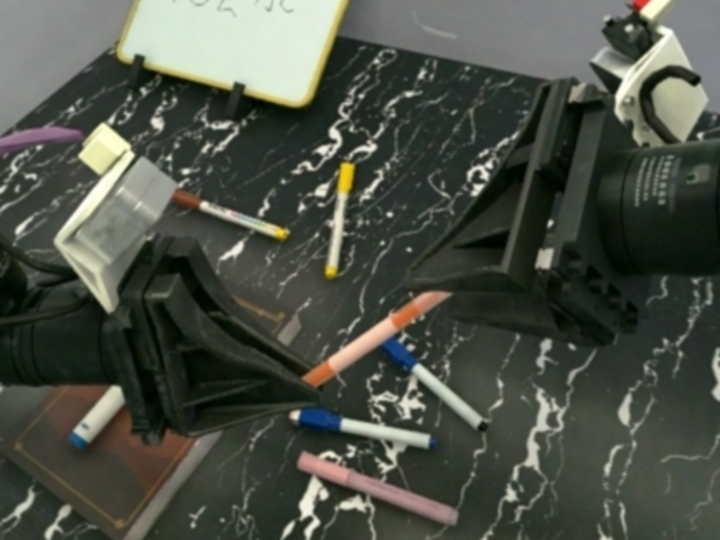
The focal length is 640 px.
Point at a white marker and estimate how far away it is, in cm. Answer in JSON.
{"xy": [389, 432], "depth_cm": 47.7}
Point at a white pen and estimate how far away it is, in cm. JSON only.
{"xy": [336, 239], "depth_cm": 60.2}
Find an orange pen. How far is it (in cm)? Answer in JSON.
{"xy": [387, 325], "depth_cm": 35.7}
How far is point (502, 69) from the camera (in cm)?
78.1
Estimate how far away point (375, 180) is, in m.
0.661
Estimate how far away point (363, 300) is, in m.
0.567
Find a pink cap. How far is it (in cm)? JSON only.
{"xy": [340, 476], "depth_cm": 45.7}
